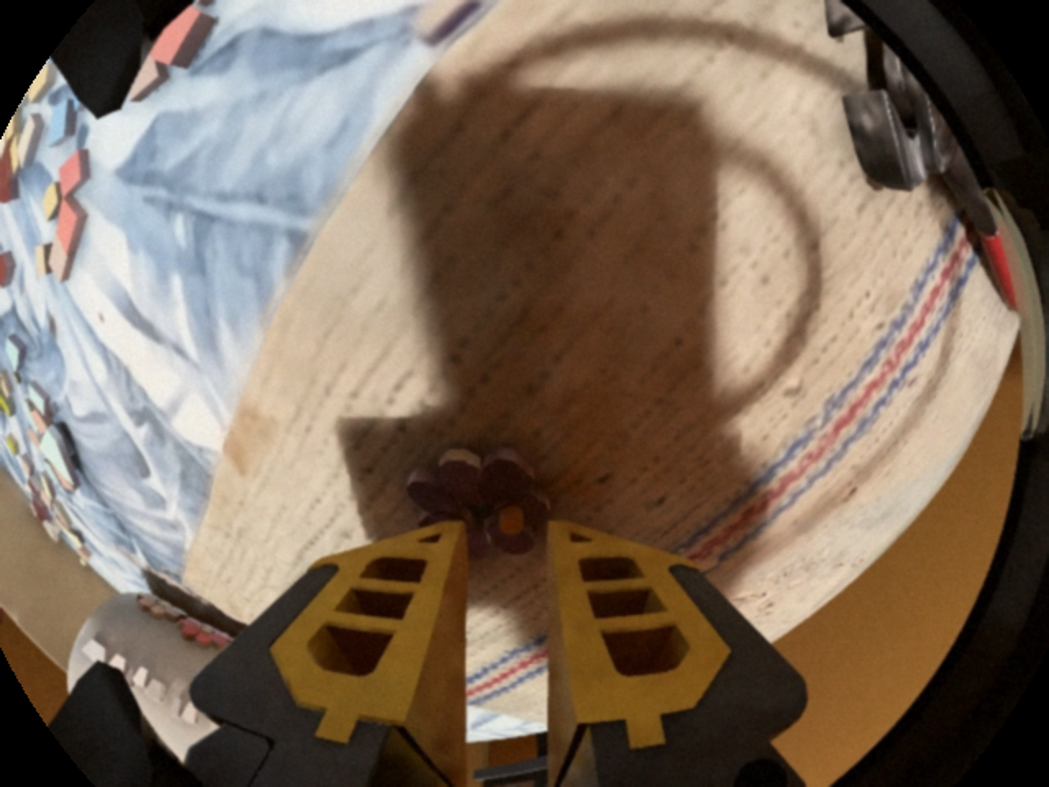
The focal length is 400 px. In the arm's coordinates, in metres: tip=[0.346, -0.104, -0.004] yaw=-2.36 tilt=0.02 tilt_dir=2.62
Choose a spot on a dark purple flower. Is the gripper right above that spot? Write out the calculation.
Dark purple flower: pixel (513, 469)
Going straight down, the gripper lands at: (506, 524)
Offset right in the image: about 0.002 m
Offset up in the image: about 0.013 m
Image right, in the arm's axes = (cos(yaw), sin(yaw)) = (cos(-2.36), sin(-2.36)) = (-0.710, -0.704)
Image up, in the arm's axes = (-sin(yaw), cos(yaw)) = (0.704, -0.710)
Move = offset right * image right + offset up * image up = 0.002 * (-0.710, -0.704) + 0.013 * (0.704, -0.710) = (0.008, -0.011) m
Target = tip + move = (0.346, -0.104) + (0.008, -0.011) = (0.354, -0.115) m
Length of the move = sqrt(0.008^2 + (-0.011)^2) = 0.014 m
Lined up (within 0.02 m)? 0.014 < 0.02, so yes
